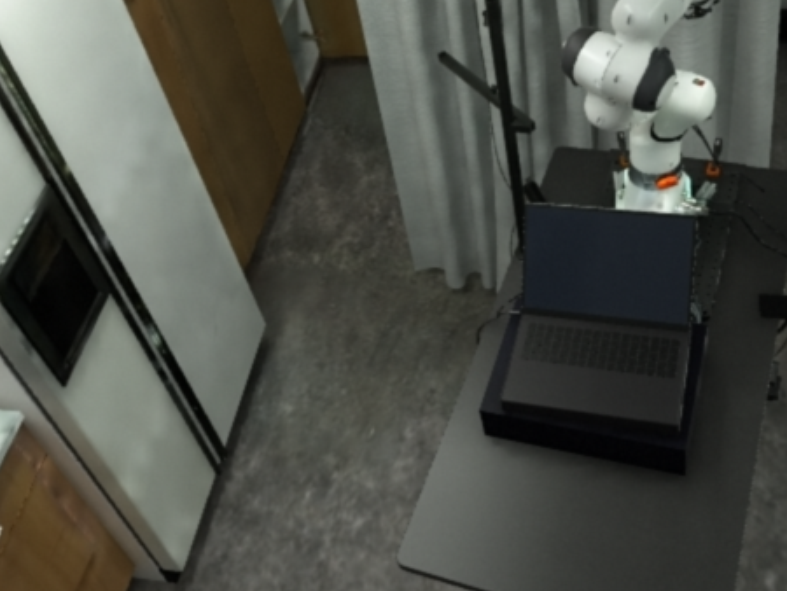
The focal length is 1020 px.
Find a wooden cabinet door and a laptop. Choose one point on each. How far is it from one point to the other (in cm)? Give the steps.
Wooden cabinet door: pixel (200, 18), depth ≈ 319.2 cm
Laptop: pixel (618, 348), depth ≈ 202.2 cm
Difference in the image plane ≈ 134.4 cm
Depth difference = 319.2 − 202.2 = 117.0 cm
Distance = √(difference in the image plane² + depth difference²) = √(134.4² + 117.0²) = 178.2 cm
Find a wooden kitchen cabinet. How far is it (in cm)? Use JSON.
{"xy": [27, 451], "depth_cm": 235.1}
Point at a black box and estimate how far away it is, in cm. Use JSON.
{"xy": [632, 448], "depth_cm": 194.1}
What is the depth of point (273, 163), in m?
3.78
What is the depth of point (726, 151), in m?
2.96
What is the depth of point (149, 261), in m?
2.62
